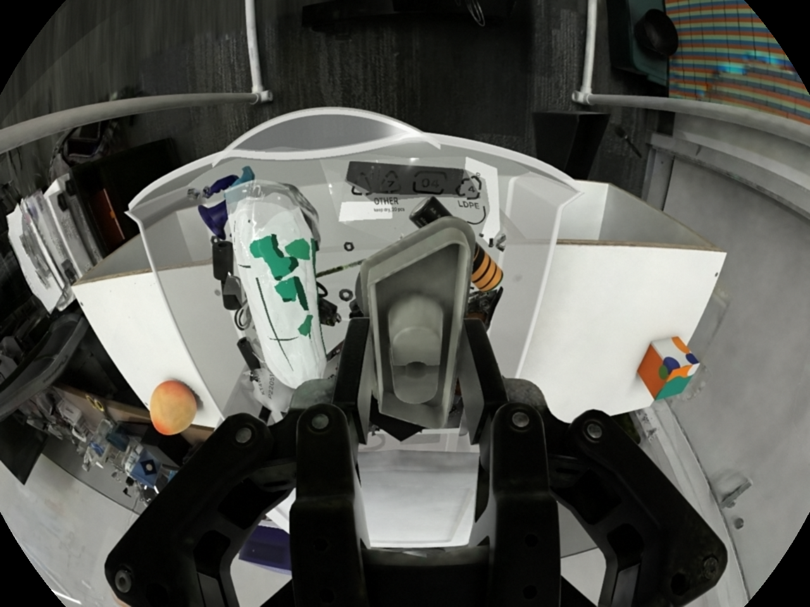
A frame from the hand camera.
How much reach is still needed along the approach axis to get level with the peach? roughly 4.4 inches
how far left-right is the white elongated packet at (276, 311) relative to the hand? left by 2.1 inches
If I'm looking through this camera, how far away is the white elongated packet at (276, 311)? roughly 4.5 inches
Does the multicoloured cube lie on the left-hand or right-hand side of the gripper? right
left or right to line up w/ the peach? left
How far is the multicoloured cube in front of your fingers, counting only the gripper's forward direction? roughly 4.1 inches
